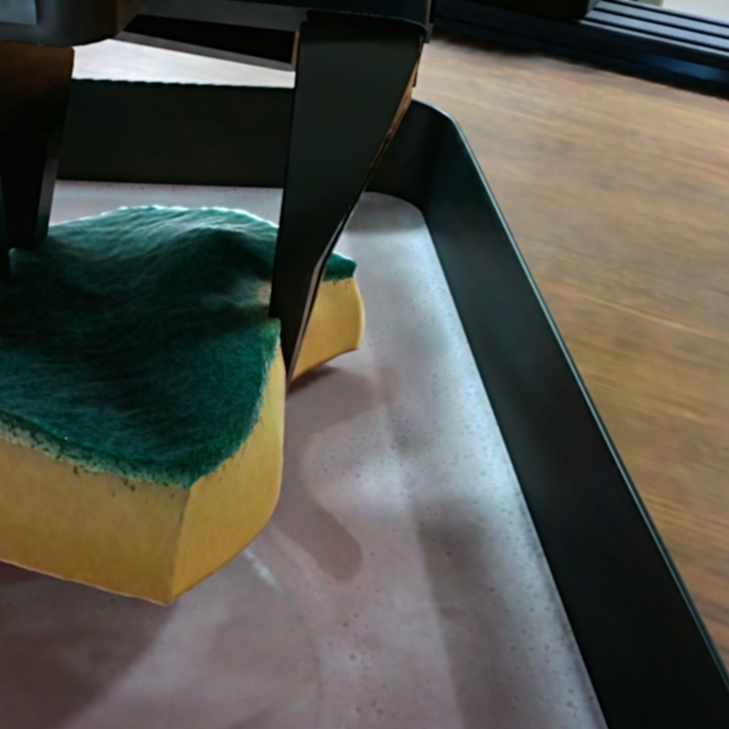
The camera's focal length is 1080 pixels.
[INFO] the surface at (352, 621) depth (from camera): 20.1 cm
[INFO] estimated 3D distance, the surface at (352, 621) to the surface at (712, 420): 13.2 cm
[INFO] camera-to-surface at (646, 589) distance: 18.0 cm
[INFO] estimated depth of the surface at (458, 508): 23.0 cm
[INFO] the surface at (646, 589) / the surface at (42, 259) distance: 13.5 cm
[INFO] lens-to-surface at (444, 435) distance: 25.0 cm
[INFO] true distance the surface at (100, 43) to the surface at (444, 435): 30.8 cm
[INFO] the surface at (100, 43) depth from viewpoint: 47.7 cm
